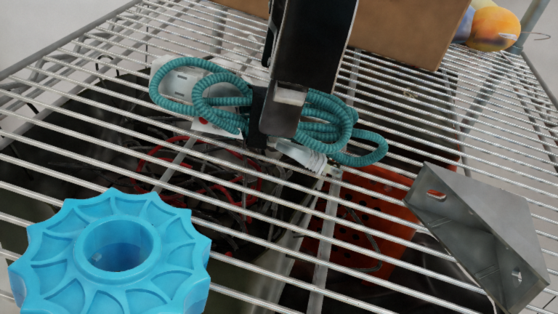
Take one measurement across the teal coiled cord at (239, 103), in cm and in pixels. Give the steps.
True span: about 18.4 cm
Edge pixels: (150, 71), (383, 156)
Apparent span = sqrt((383 - 150)^2 + (156 - 71)^2) = 248 px
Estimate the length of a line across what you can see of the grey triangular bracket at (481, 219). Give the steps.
True span: about 10.0 cm
Edge pixels: (428, 162), (544, 287)
Apparent span = sqrt((544 - 428)^2 + (287 - 162)^2) = 171 px
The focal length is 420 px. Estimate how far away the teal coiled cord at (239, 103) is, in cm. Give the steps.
Distance from the camera = focal length * true span / apparent span = 420 * 18.4 / 248 = 31.2 cm
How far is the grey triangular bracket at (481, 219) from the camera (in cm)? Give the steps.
Distance from the camera = focal length * true span / apparent span = 420 * 10.0 / 171 = 24.6 cm
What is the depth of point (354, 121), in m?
0.328
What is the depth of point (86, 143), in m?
0.494
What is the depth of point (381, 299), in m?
0.635
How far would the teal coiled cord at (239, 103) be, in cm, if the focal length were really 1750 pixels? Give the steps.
Distance from the camera = focal length * true span / apparent span = 1750 * 18.4 / 248 = 129.8 cm
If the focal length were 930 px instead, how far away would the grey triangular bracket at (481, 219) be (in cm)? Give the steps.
Distance from the camera = focal length * true span / apparent span = 930 * 10.0 / 171 = 54.4 cm
